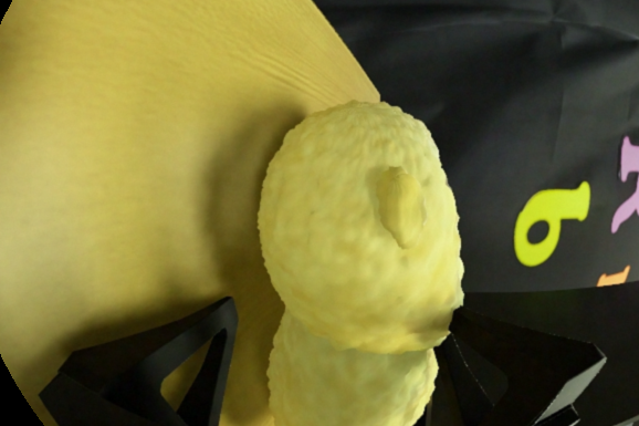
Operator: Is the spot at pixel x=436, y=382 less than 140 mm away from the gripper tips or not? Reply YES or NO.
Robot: NO
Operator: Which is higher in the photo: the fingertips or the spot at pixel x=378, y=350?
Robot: the fingertips
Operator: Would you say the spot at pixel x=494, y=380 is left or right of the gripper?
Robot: right
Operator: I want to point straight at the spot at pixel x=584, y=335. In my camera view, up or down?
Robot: down
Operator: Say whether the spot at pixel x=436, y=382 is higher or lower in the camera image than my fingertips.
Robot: lower
